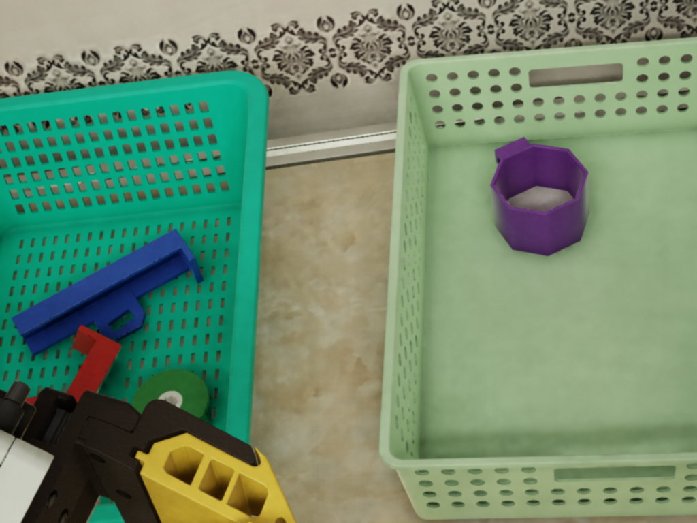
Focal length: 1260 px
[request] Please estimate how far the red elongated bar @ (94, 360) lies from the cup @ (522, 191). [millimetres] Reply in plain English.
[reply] Straight line: 324 mm.
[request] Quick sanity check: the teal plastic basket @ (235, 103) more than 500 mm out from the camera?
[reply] Yes.
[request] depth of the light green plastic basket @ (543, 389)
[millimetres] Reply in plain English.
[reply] Estimated at 810 mm.
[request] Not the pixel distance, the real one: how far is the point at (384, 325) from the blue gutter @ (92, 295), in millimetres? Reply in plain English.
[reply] roughly 205 mm
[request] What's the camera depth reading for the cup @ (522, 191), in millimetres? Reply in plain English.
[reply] It's roughly 912 mm from the lens.
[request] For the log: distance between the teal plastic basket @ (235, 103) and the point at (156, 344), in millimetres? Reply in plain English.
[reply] roughly 179 mm
